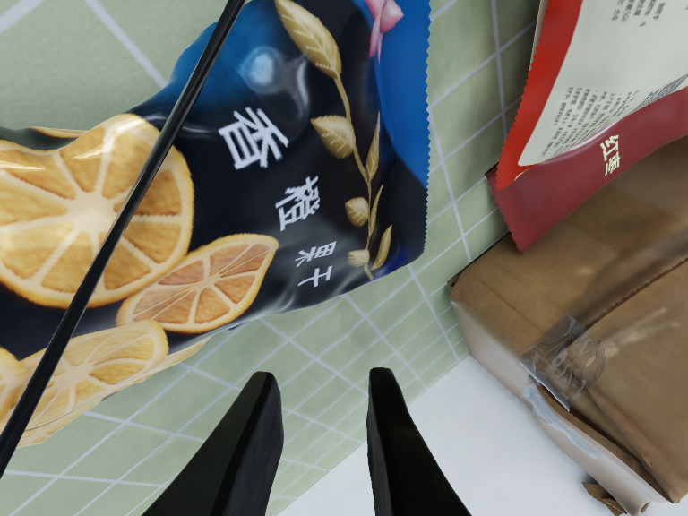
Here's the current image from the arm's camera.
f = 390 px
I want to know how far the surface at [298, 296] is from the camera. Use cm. The depth is 16.1 centimetres.
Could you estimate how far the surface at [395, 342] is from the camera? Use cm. The camera is 33.6 centimetres from the surface at [395, 342].
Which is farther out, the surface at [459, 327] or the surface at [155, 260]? The surface at [459, 327] is further.
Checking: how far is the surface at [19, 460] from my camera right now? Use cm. I'd say 19.9 centimetres.
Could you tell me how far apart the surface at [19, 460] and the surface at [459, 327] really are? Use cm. Close to 34.0 centimetres.
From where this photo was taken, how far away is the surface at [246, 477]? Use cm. The depth is 7.9 centimetres.
